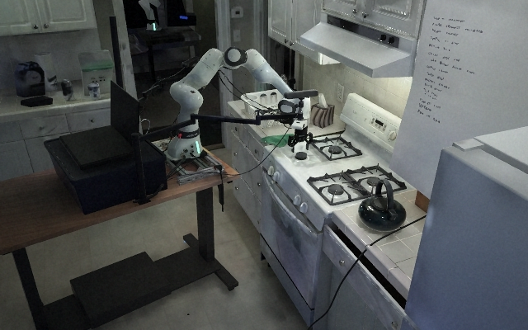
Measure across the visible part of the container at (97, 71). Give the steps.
Actual size: about 22.3 cm
Edges: (81, 74), (112, 70)
Size in pixels = sqrt((112 - 81)^2 + (74 - 70)^2) = 31 px
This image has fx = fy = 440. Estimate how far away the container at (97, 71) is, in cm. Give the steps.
Distance from the camera = focal length * actual size / size in pixels = 440 * 22.3 / 31 = 316.5 cm
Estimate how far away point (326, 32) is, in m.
2.295
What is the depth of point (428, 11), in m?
1.675
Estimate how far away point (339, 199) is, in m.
2.202
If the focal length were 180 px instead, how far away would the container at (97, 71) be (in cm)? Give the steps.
Distance from the camera = focal length * actual size / size in pixels = 180 * 22.3 / 31 = 129.5 cm
